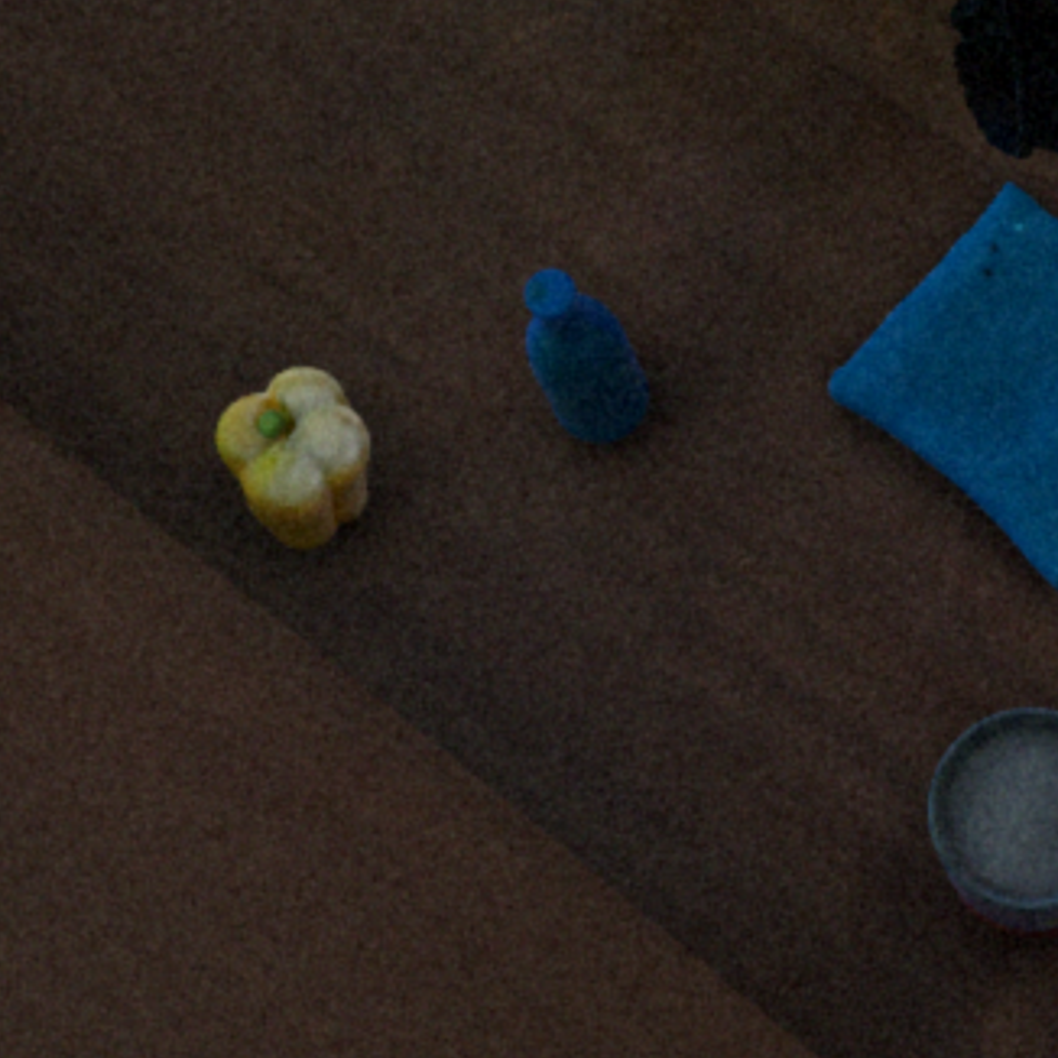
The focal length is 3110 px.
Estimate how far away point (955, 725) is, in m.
1.07
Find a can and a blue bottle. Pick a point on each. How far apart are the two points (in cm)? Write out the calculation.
Can: pixel (1056, 861), depth ≈ 99.7 cm
Blue bottle: pixel (559, 329), depth ≈ 104.0 cm
Gap in the image plane ≈ 23.5 cm
Depth gap = 104.0 - 99.7 = 4.3 cm
Straight-line distance = √(gap in the image plane² + depth gap²) = √(23.5² + 4.3²) = 23.9 cm
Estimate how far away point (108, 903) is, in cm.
94.0
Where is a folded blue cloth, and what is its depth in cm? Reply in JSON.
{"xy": [991, 358], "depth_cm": 110.5}
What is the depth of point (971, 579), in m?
1.09
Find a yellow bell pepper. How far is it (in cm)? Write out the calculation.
Position in the image: (296, 452)
Edge pixels: (260, 393), (343, 522)
Size in pixels = √((343 - 260)² + (522 - 393)²) = 153 px
Physical size ≈ 5.5 cm
Distance from the camera = focal length · physical size / size in pixels = 3110 · 5.5 / 153 = 111.8 cm
